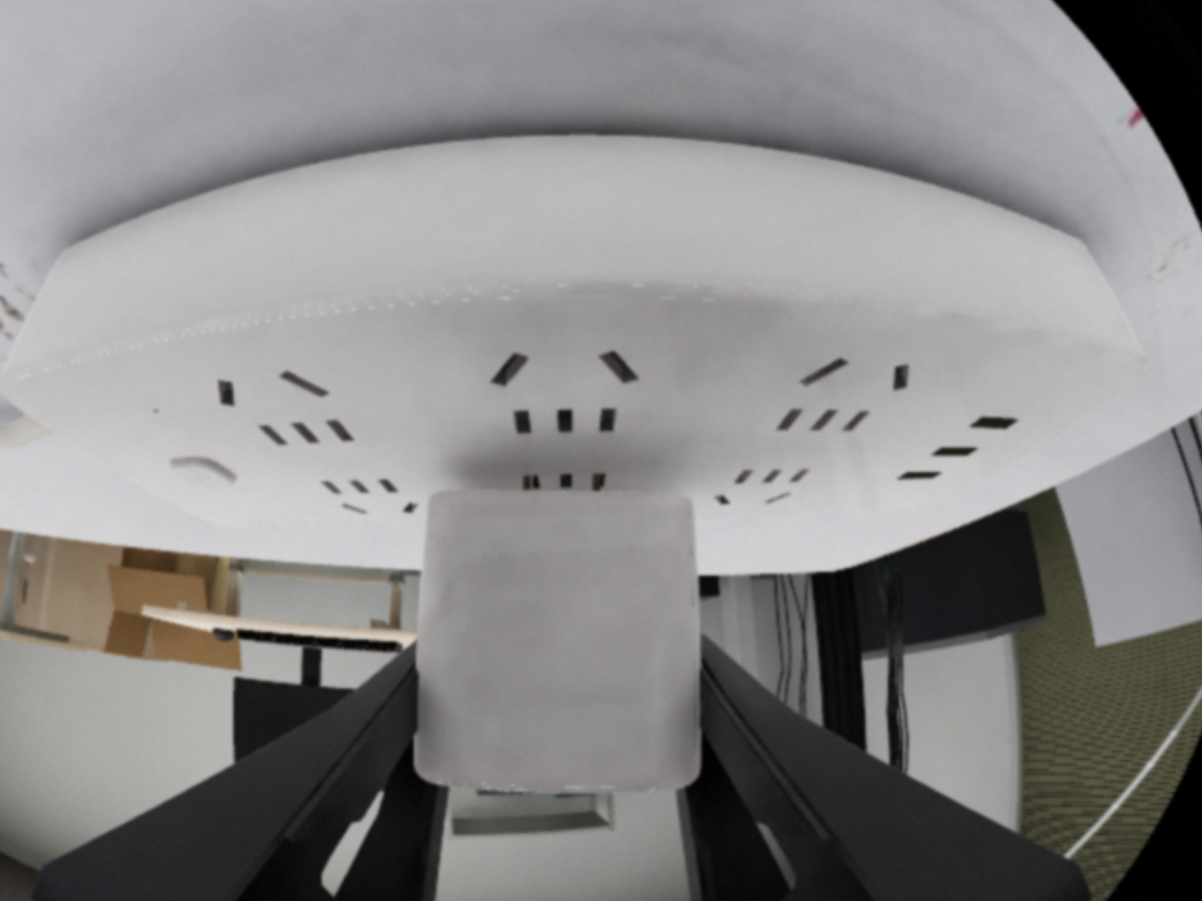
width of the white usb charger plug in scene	4.5 cm.
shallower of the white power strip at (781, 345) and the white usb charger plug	The white power strip.
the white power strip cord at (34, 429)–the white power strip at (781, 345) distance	18.4 cm.
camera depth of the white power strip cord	9.2 cm.
